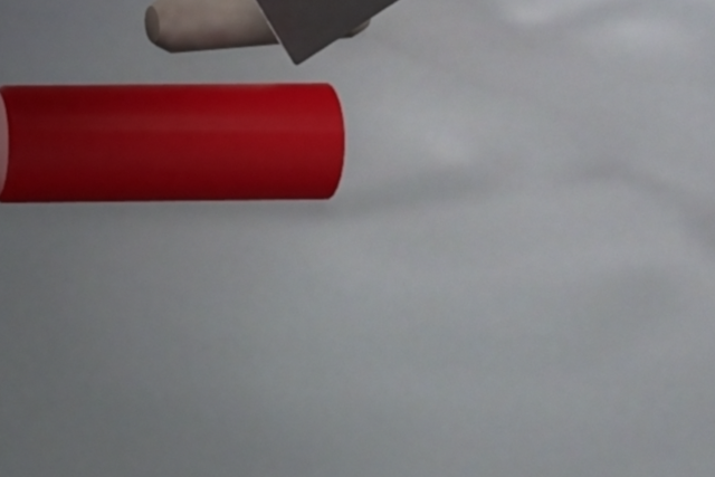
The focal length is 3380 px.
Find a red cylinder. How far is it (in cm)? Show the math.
Pixel: (148, 143)
Edge pixels: (163, 84), (164, 201)
Span in pixels = √((164 - 163)² + (201 - 84)²) = 117 px
Actual span ≈ 1.5 cm
Distance = focal length · actual span / span in pixels = 3380 · 1.5 / 117 = 43.3 cm
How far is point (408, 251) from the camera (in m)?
0.44
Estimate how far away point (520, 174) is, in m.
0.46
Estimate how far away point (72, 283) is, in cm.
41.7
